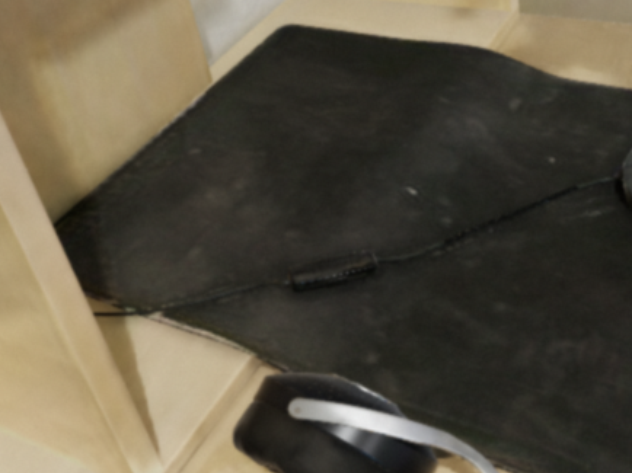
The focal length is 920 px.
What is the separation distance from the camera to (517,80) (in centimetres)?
81.3

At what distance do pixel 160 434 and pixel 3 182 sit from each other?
22.7cm

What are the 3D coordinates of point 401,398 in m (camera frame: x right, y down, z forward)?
(0.053, 0.100, 0.575)

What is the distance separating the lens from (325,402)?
448 millimetres

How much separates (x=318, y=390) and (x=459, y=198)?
0.956 ft

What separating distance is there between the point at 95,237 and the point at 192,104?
0.637 ft

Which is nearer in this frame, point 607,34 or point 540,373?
point 540,373

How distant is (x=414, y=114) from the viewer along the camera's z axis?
2.557 ft

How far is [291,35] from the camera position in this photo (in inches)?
36.90

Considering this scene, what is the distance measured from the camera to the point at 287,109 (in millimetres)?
827

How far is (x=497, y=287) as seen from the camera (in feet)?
2.078

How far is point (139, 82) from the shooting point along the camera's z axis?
31.77 inches

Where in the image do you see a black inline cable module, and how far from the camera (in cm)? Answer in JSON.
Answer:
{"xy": [305, 275], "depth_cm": 63.0}

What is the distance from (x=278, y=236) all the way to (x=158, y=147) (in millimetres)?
190

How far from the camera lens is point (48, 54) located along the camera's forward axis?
0.712 metres

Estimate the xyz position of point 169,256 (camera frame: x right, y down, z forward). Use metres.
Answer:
(-0.111, 0.015, 0.696)
